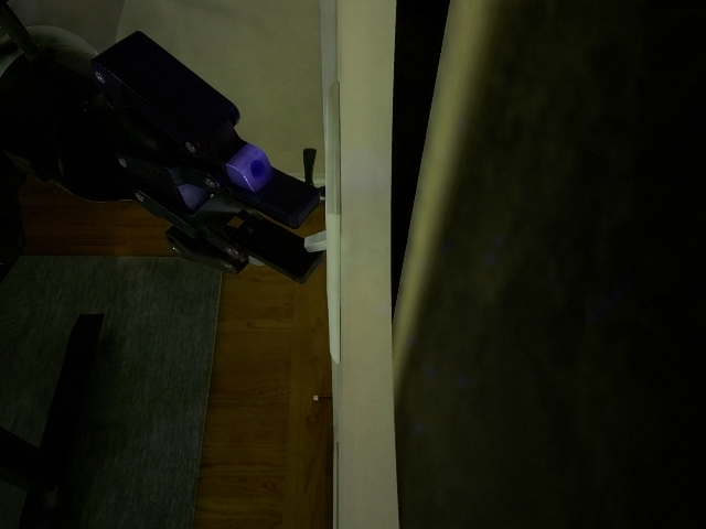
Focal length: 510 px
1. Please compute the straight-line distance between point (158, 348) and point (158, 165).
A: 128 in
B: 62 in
B
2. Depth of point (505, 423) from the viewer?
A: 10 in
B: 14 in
B
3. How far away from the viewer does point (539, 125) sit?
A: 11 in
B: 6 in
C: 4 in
A
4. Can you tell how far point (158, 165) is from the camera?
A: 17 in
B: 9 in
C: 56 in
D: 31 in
B
